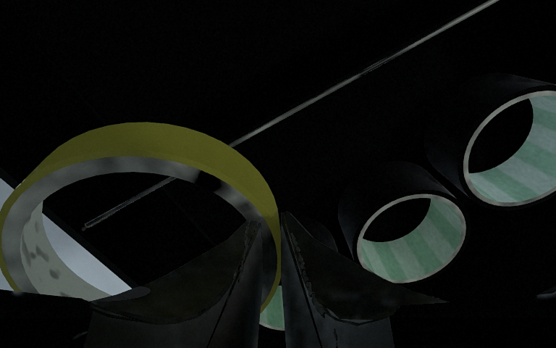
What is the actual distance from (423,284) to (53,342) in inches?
11.07

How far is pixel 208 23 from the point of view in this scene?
0.727 feet

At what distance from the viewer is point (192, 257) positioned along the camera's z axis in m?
0.267

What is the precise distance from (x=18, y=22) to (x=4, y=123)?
0.086m

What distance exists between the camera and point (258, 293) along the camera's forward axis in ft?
0.310

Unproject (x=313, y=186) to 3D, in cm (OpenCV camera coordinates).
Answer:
(2.9, 1.0, 27.9)

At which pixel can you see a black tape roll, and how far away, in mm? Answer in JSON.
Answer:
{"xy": [415, 259], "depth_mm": 278}

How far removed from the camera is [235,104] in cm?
24.6

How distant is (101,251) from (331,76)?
0.527 ft

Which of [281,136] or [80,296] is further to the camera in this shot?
[281,136]

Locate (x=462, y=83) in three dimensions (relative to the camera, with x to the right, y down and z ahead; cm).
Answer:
(13.4, -6.6, 24.6)

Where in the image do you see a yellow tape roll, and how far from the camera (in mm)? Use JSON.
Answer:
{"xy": [142, 154], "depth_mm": 86}

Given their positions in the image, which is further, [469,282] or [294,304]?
[469,282]

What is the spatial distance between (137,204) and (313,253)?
0.204 meters

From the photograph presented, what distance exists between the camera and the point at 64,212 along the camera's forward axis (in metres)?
0.187

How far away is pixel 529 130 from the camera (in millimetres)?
267

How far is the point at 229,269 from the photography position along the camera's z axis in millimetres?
59

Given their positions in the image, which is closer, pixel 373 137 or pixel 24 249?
pixel 24 249

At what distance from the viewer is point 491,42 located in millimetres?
238
